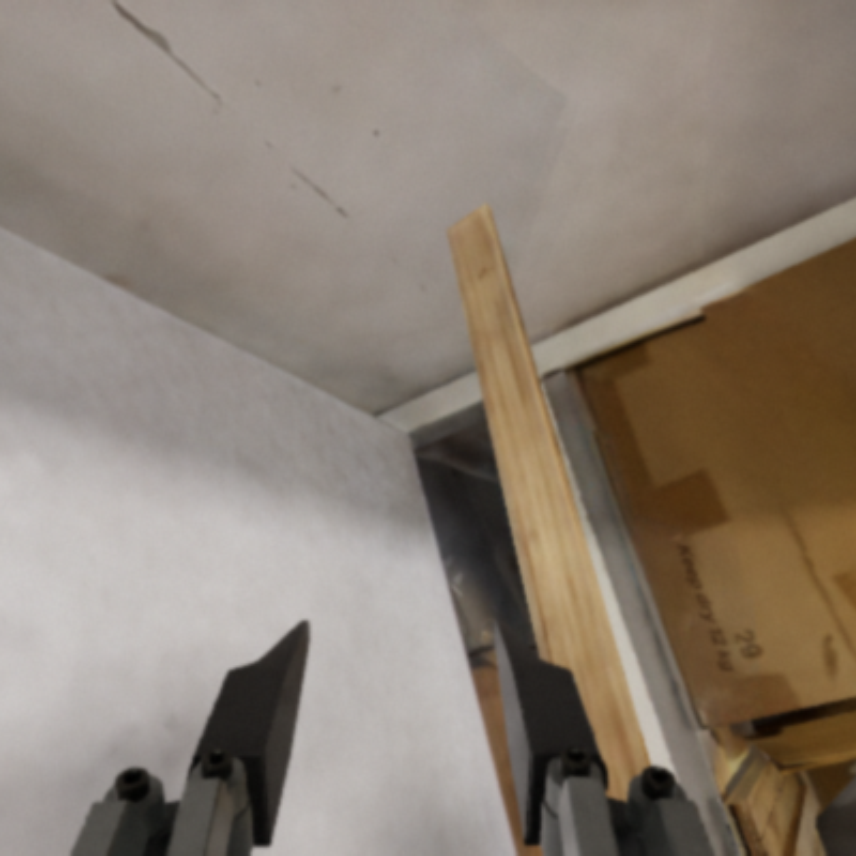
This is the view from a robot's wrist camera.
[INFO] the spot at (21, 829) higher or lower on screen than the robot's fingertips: lower
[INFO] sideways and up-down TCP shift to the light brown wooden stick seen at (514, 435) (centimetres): right: 5.4, up: 0.0
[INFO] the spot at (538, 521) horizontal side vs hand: right
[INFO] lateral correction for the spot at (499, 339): right
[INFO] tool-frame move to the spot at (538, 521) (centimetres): right: 6.0, down: 3.0, forward: 14.5
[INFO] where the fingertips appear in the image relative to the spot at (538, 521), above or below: below
